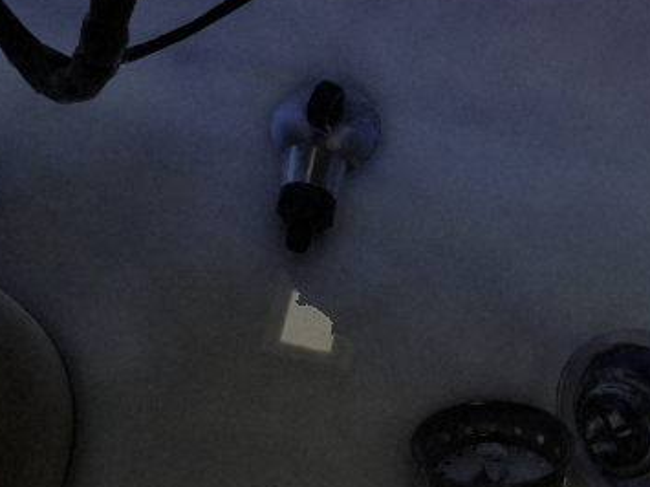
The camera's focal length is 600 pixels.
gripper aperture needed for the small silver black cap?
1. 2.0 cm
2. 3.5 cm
2. 3.5 cm

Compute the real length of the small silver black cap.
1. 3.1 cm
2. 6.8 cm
2. 6.8 cm

